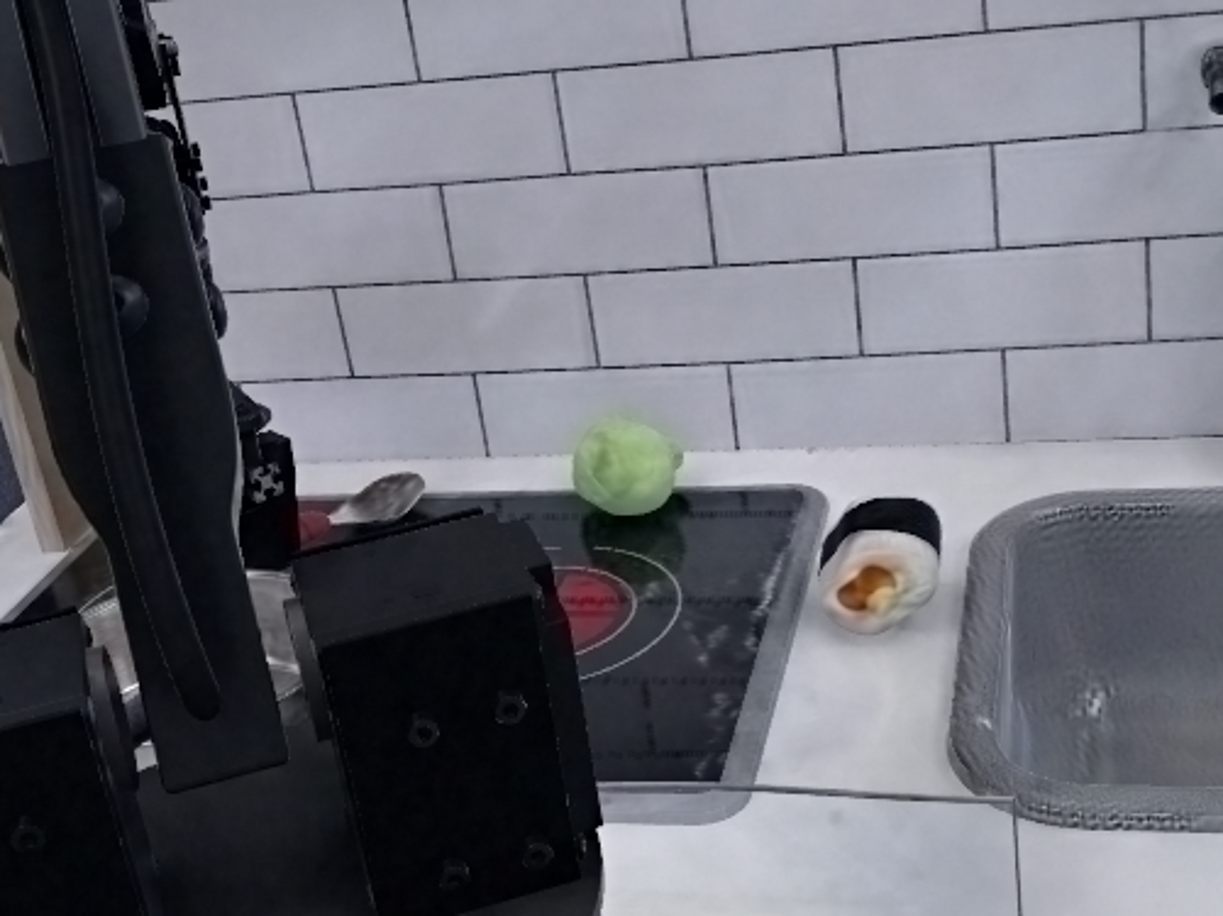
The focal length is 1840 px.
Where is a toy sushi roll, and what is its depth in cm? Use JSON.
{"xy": [870, 560], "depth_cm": 54.0}
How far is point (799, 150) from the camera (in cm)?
63.4
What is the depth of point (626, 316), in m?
0.678
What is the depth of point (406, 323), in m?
0.701
